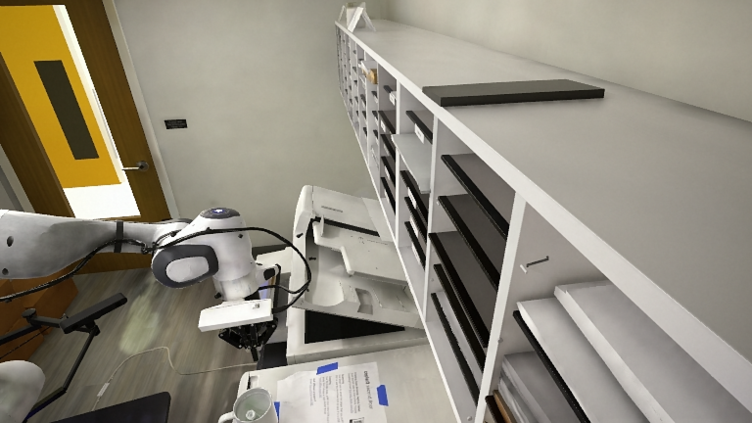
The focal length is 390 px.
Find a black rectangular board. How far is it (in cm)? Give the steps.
Position in the image: (462, 93)
Endpoints: (428, 96), (600, 87)
Size in pixels = sqrt((600 - 428)^2 + (96 - 87)^2) = 172 px
Physical size: about 23.8 cm
Depth = focal length * physical size / size in pixels = 390 * 23.8 / 172 = 54.0 cm
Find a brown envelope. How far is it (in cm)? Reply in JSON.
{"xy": [504, 407], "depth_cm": 40.5}
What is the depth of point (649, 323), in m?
0.310
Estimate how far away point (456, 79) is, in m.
0.657
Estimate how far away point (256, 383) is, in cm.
109.3
